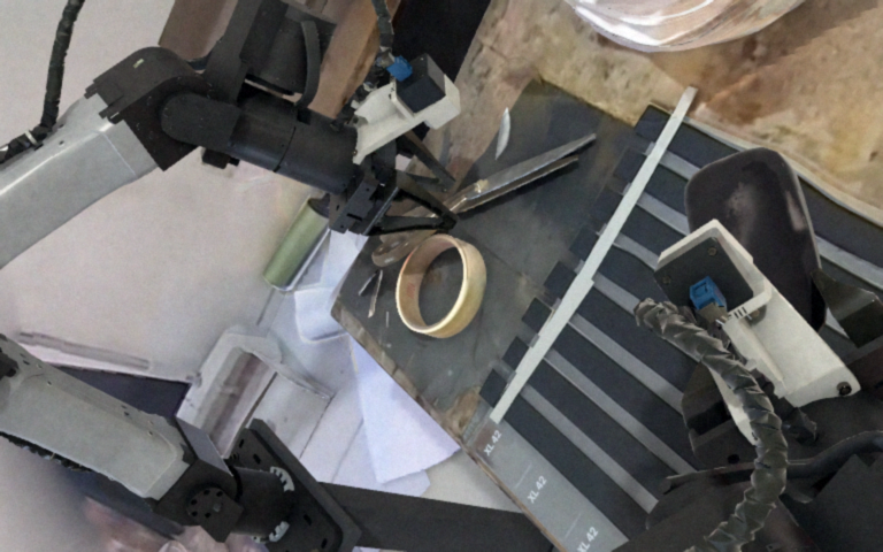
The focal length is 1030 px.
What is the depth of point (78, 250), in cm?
160.4
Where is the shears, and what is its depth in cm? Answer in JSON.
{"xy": [523, 170], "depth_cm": 88.7}
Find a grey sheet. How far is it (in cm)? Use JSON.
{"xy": [498, 439], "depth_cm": 84.5}
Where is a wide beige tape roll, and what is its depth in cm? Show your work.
Location: (473, 277)
Edge pixels: (425, 333), (457, 238)
Size in pixels = sqrt((457 - 425)**2 + (333 - 238)**2) = 100 px
Physical size ~ 8.9 cm
Distance = focal length * physical size / size in pixels = 1030 * 8.9 / 100 = 91.7 cm
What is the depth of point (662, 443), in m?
0.735
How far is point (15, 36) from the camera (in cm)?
141.5
